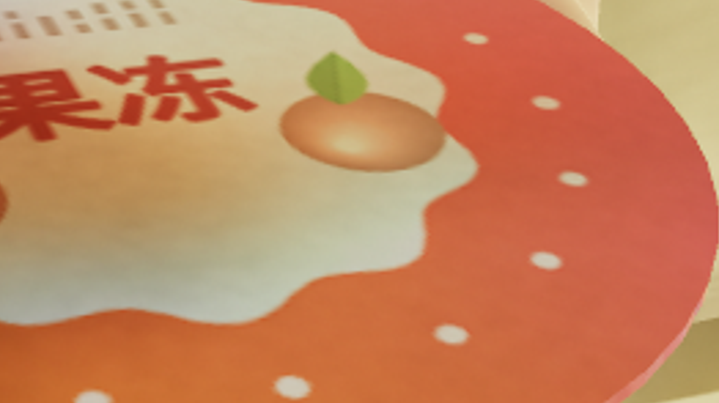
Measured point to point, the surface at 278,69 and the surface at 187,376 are 4.0cm apart.
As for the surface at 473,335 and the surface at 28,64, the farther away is the surface at 28,64.
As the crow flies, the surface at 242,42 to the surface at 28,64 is 1.7cm.
